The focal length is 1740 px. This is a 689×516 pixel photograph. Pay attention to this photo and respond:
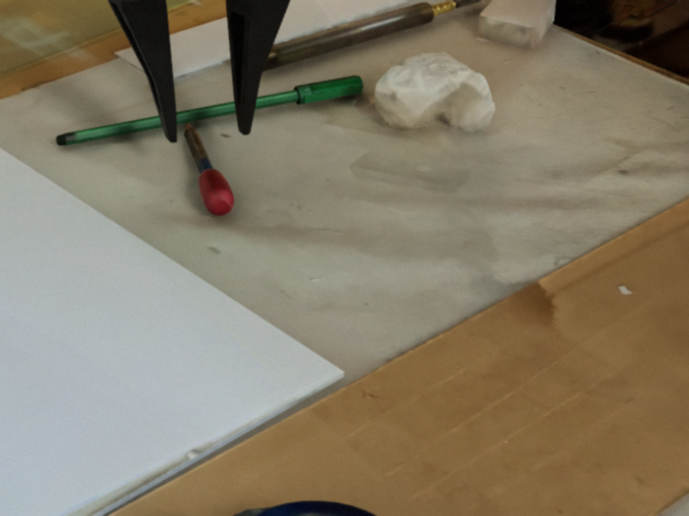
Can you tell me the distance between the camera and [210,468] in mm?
663

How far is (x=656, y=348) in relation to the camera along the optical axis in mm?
735

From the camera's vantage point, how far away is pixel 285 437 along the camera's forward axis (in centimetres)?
68.0

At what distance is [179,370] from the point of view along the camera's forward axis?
717 millimetres

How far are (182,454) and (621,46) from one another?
184.7cm

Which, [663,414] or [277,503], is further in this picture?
[663,414]

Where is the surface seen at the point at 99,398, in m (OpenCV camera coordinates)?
(-0.099, 0.057, 0.700)

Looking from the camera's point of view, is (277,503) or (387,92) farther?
(387,92)

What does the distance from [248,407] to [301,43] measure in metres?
0.32

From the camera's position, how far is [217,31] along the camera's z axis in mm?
1001

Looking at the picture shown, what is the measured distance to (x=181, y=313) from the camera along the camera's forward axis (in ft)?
2.47

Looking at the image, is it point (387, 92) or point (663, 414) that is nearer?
point (663, 414)

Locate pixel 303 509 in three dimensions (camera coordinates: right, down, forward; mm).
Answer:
(-14, 85, 590)

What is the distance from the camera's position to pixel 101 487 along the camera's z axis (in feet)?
2.14

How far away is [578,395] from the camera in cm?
70.6

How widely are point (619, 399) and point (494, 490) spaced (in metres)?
0.08

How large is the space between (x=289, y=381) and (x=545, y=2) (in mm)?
385
